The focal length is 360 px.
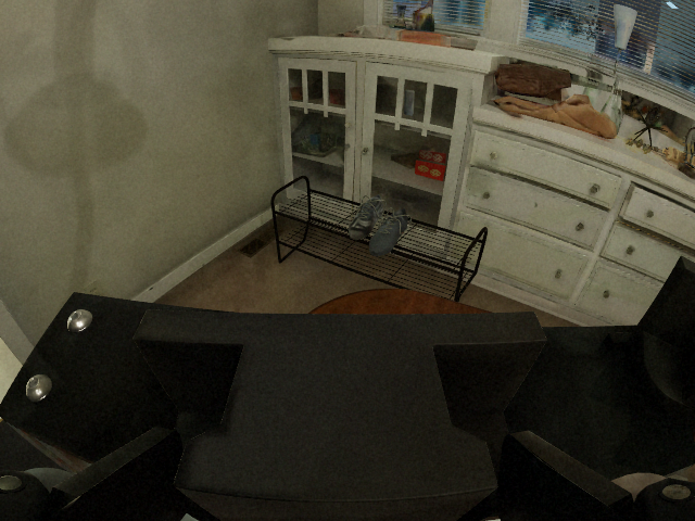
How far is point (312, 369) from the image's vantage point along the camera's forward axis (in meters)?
0.070

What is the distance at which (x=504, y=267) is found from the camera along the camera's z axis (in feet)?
5.236

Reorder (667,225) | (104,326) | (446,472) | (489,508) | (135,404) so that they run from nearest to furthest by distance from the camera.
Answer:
1. (446,472)
2. (489,508)
3. (135,404)
4. (104,326)
5. (667,225)

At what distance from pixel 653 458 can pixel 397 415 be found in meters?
0.114

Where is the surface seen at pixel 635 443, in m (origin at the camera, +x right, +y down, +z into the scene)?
(0.106, 0.067, 0.089)

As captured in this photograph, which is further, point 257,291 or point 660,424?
point 257,291

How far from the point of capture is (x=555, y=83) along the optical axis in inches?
47.51

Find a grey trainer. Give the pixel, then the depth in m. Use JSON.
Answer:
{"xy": [377, 249], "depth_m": 1.395}

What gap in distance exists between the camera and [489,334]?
0.255 feet

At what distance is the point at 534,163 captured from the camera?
1254 mm

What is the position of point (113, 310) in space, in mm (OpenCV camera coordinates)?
(-108, 23, 139)

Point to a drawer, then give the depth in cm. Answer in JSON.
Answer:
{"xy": [558, 208], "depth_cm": 130.9}

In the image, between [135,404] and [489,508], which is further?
[135,404]

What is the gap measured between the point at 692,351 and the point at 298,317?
17.2 centimetres

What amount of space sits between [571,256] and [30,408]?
1.701m

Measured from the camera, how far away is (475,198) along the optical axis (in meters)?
1.506

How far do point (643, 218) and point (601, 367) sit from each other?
4.677 feet

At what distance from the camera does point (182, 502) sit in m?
0.062

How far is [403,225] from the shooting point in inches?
58.12
